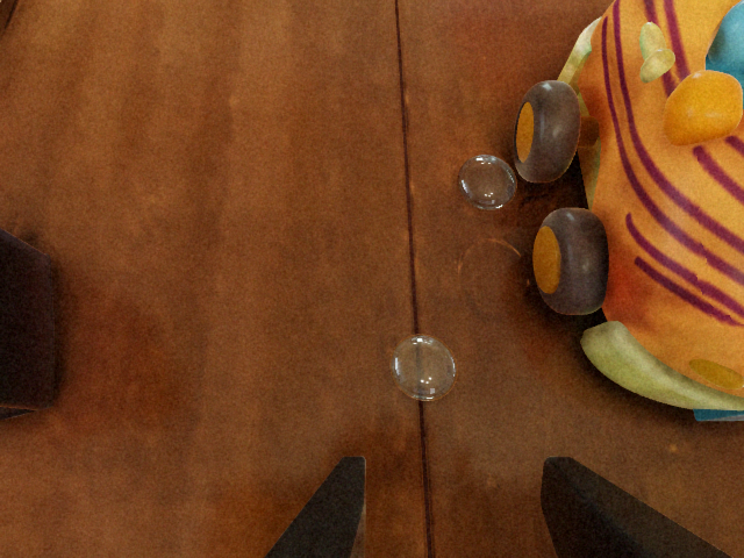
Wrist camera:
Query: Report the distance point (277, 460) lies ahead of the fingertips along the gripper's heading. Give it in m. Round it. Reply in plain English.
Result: The fingertips would draw level with point (277, 460) after a forward move of 0.03m.
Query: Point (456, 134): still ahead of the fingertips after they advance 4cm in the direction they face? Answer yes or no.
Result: Yes
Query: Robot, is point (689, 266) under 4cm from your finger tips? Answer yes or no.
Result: No
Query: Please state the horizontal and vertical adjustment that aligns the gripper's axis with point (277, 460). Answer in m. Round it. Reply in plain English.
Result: The alignment correction needed for point (277, 460) in gripper coordinates is 0.04m to the left and 0.02m down.
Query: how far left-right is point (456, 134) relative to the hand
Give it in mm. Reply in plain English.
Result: The horizontal offset in the image from the tool tip to point (456, 134) is 15mm to the right.
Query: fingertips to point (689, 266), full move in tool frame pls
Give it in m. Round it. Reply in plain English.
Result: The hand-frame displacement from the fingertips to point (689, 266) is 0.05m to the right, 0.04m up and 0.01m forward.
